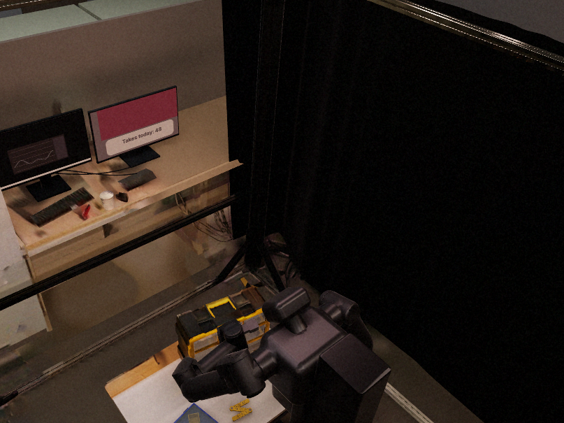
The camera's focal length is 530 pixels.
### How long would a straight line from the surface at <444, 184> to the keyboard at <80, 194> be?
a: 14.0 meters
b: 3.9 meters
c: 7.4 meters
d: 2.0 meters
d

### What distance is the surface at <41, 220> from the camera at?
a: 2.9 meters
b: 2.0 meters
a

### Let me check the distance from the surface at <251, 117> to the screen at <47, 138>.
a: 0.6 meters
b: 1.2 meters
b

### As seen in the photo, which lies farther from the camera: the surface at <562, 104> or the surface at <458, 239>?
a: the surface at <562, 104>
b: the surface at <458, 239>
b

### Estimate how far from the lens the surface at <251, 117> is.
a: 3.4 meters
b: 6.2 meters
a

